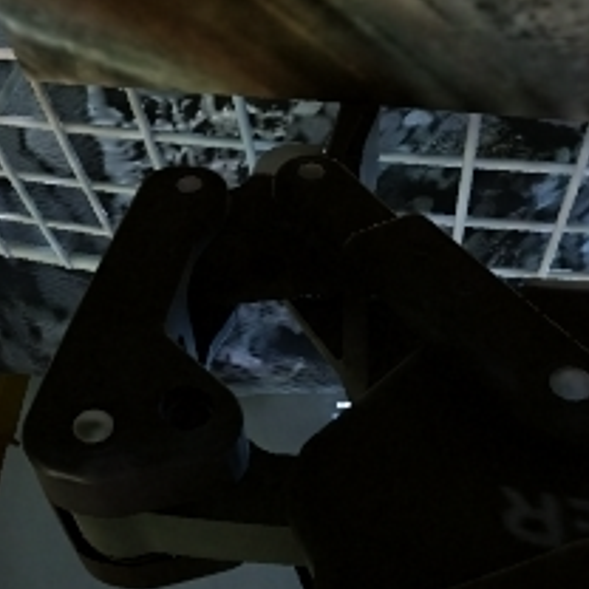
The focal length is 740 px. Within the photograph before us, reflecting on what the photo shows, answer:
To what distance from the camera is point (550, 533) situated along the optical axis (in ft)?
0.220

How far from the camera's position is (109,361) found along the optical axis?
0.084 meters

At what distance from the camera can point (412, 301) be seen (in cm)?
8.6

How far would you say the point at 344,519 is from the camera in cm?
7.1

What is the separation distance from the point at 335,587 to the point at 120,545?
28 millimetres

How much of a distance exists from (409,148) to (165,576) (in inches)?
25.99

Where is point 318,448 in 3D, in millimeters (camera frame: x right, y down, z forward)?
(2, 16, 78)

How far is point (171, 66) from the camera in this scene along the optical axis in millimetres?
135

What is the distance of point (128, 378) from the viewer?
0.269 ft

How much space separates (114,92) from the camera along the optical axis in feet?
2.215

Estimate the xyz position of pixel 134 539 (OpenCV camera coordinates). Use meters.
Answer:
(-0.019, 0.028, 0.082)

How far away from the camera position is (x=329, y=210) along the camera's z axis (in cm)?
10.6

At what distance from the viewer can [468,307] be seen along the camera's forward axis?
8.3 cm

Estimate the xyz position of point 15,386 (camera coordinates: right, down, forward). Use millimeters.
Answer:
(-660, 238, 1693)
